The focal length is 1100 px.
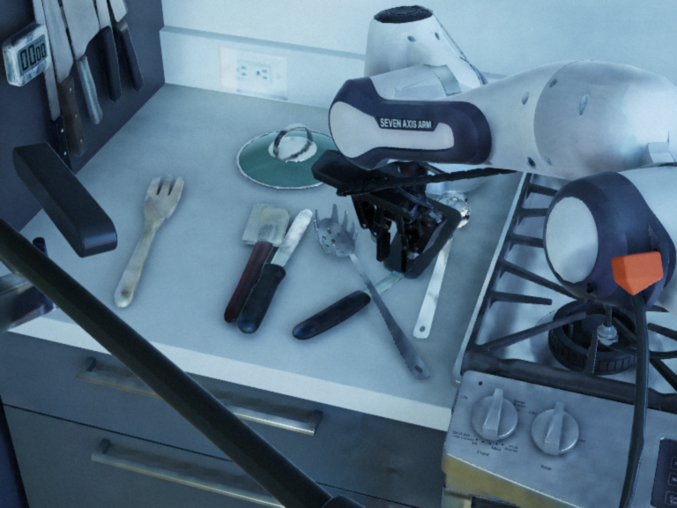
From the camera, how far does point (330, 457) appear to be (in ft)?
4.749

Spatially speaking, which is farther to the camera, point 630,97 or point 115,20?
point 115,20

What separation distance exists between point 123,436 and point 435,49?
0.719m

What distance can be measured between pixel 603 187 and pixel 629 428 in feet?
1.582

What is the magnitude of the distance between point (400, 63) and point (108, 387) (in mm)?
610

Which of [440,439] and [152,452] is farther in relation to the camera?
[152,452]

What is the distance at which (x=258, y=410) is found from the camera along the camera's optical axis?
1438 mm

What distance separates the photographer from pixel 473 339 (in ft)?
4.389

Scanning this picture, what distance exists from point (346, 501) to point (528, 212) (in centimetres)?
90.0

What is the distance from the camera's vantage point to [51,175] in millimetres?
962

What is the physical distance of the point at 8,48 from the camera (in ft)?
4.666

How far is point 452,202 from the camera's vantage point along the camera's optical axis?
5.195 feet

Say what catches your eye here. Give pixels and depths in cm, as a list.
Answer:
- dark-handled utensil [261,302]: 143.2 cm
- scraper [263,223]: 158.9 cm
- kitchen knife [105,37]: 167.0 cm
- cleaver [84,30]: 161.8 cm
- steel ladle [429,302]: 145.7 cm

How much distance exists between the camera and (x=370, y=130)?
1.148 metres

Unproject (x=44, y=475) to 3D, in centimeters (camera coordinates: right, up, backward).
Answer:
(-44.7, -33.7, -167.8)

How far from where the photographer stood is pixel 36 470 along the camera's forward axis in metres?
1.676

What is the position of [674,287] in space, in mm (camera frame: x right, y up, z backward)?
(256, -25, -840)

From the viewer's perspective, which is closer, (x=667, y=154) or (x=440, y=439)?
(x=667, y=154)
